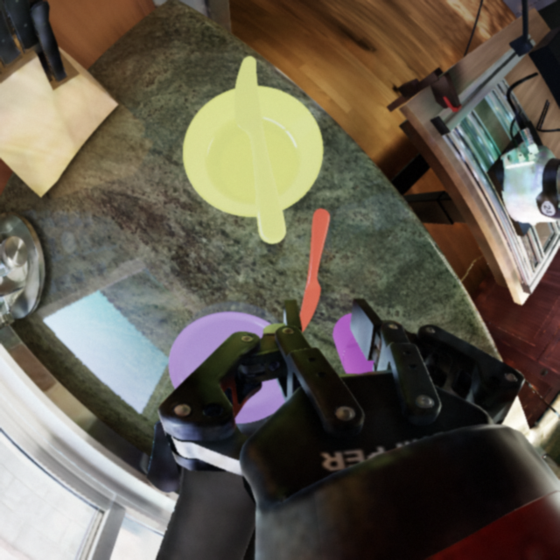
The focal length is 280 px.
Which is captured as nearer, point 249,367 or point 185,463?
point 185,463

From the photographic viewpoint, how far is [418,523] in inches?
0.98

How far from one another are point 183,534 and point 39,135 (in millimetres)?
505

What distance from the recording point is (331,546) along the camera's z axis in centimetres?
2.8

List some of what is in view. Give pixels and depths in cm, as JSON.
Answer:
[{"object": "red-orange knife", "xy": [320, 234], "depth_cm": 36.1}, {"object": "yellow knife", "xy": [247, 113], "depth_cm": 20.6}, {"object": "black knife handle", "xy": [57, 66], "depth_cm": 16.1}]

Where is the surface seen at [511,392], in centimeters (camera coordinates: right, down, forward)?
(8.8, 4.3, 7.5)

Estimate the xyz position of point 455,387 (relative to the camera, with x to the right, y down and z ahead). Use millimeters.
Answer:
(81, 49, 106)

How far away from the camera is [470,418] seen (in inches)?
2.67

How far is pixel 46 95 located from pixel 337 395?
14.28 inches

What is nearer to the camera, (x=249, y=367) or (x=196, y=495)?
(x=249, y=367)

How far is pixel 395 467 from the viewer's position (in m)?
0.035

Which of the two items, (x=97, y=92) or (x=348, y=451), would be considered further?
(x=97, y=92)

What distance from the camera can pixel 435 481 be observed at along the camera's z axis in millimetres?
30

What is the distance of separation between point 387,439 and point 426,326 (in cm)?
7.5

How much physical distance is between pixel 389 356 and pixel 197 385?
73 mm

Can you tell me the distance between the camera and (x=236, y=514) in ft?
0.964

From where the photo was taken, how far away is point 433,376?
0.395 feet

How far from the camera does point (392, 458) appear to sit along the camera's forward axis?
38 mm
